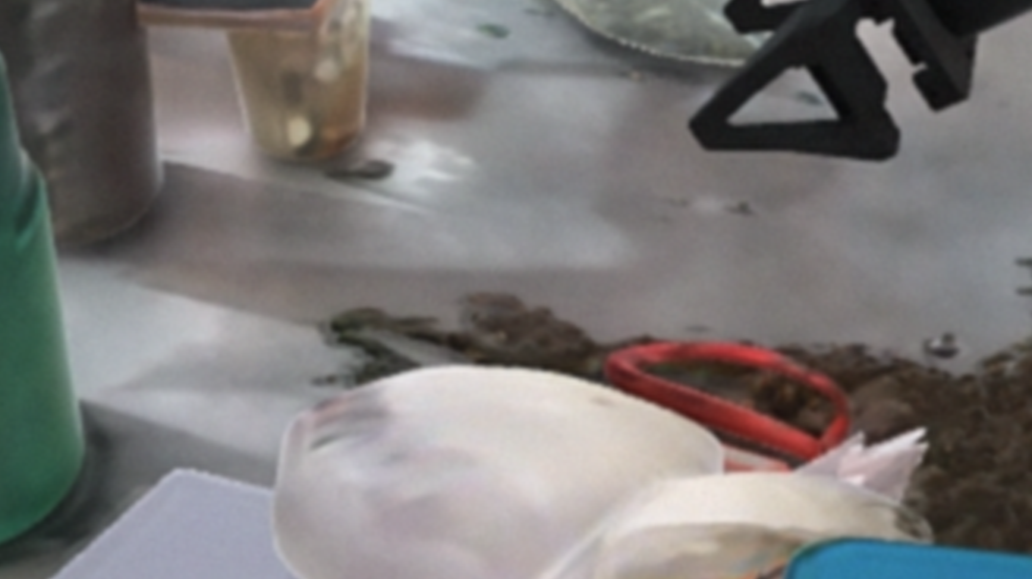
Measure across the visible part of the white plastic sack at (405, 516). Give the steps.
Real span ≈ 26.0 cm
Endpoints: (110, 525), (899, 502)
Span in the image = √((899 − 110)² + (525 − 502)²) = 789 px
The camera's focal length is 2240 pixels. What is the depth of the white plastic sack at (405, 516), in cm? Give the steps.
Distance = focal length × real span ÷ span in the image = 2240 × 26.0 ÷ 789 = 73.8 cm
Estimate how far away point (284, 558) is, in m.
0.728
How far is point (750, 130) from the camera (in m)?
0.893
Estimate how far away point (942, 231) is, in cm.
88.8
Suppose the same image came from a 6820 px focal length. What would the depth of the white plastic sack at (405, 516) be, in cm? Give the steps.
Distance = focal length × real span ÷ span in the image = 6820 × 26.0 ÷ 789 = 224.7 cm
